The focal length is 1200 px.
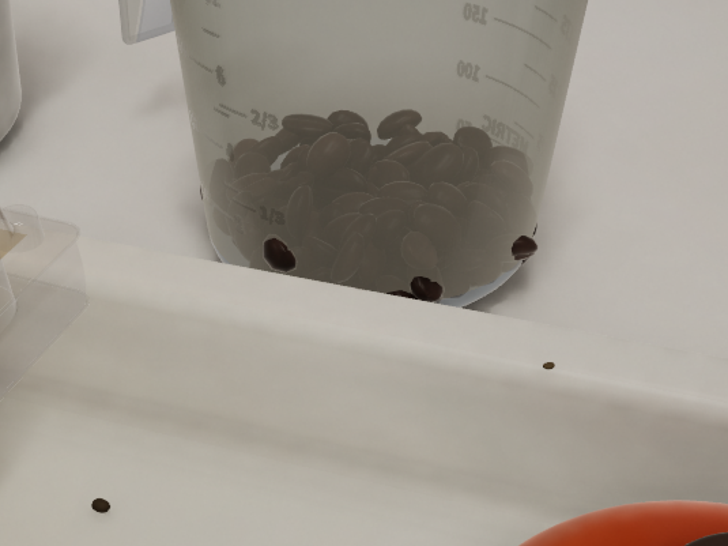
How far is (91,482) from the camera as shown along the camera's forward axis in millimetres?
189

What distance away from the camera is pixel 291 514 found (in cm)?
18.5

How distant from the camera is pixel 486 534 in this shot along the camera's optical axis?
0.183 metres

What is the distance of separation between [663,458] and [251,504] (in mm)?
62

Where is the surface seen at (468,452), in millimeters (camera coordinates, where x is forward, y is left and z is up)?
(184, -16, -27)

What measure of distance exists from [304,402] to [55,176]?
12.2 cm

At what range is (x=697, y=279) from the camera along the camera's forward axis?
9.89 inches

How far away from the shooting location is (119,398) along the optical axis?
198 millimetres

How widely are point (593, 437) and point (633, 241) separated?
9.5cm

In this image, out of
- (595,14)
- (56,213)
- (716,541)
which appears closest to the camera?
(716,541)

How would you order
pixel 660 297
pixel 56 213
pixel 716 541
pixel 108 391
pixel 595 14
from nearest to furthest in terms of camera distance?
pixel 716 541, pixel 108 391, pixel 660 297, pixel 56 213, pixel 595 14

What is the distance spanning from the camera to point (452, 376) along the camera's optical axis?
0.178 metres

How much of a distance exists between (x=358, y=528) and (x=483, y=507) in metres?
0.019

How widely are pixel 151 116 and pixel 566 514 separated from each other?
17.1 cm

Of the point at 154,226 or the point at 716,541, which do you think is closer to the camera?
the point at 716,541

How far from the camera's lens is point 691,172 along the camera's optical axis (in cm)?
28.9

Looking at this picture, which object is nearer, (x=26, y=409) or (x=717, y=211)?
(x=26, y=409)

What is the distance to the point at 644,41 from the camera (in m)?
0.352

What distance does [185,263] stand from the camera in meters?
0.192

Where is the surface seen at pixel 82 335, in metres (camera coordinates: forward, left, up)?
(0.194, 0.046, -0.010)

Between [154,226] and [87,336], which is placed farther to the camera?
[154,226]

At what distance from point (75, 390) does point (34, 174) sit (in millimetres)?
98

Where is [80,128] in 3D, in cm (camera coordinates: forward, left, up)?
(30.3, 7.2, 3.7)
